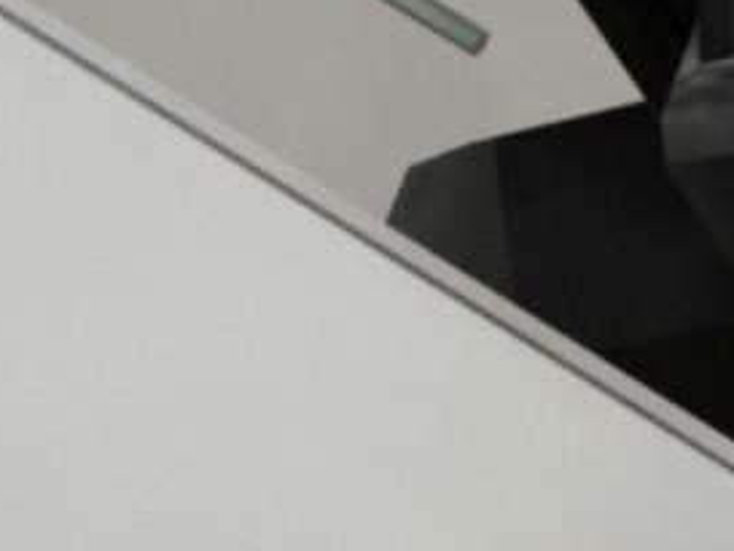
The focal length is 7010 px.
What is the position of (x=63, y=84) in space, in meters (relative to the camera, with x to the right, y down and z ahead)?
(-0.020, -0.012, 0.452)

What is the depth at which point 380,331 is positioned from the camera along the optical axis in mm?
441

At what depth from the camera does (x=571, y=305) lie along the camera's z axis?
507 mm

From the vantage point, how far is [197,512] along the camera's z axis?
436 mm

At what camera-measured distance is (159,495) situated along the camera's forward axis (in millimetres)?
437

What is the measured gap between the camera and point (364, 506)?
0.43m

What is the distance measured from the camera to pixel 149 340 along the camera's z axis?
442 millimetres

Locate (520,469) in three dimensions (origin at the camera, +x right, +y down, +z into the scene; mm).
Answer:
(10, 12, 436)

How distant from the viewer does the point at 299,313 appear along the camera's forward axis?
442 millimetres

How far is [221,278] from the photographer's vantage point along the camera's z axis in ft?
1.46

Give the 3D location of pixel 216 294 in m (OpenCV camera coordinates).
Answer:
(-0.010, 0.001, 0.443)

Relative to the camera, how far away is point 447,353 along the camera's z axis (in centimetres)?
44.0
